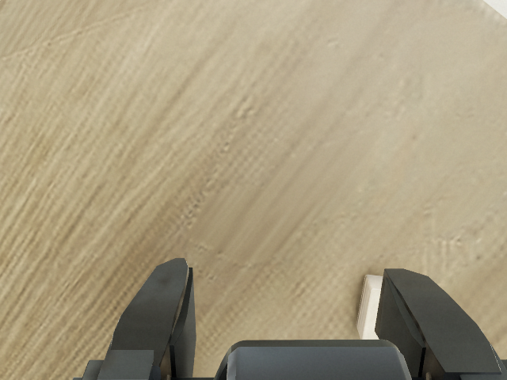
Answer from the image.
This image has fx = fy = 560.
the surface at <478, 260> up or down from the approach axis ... down
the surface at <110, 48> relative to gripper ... 2.9 inches left, then 2.0 inches up, then 4.7 inches forward
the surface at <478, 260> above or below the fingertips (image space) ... above
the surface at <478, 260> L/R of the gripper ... right
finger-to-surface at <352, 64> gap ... 5.1 inches
